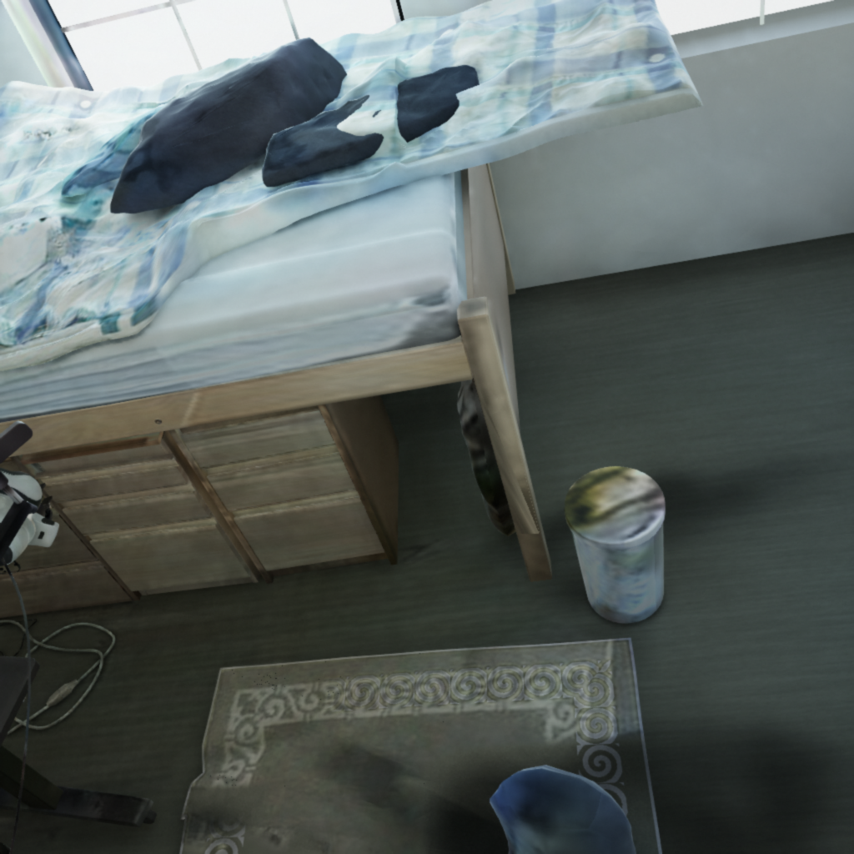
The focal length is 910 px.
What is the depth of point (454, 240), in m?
1.985
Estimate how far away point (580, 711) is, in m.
2.260
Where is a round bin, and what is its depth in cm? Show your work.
Position in the image: (633, 518)
Opposite edges: (574, 544), (663, 544)
Apparent size = 663 - 574 = 89 px
Real size ~ 21.4 cm
Distance from the camera = focal length * real size / apparent size = 910 * 21.4 / 89 = 218.8 cm
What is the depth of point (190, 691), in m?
2.578
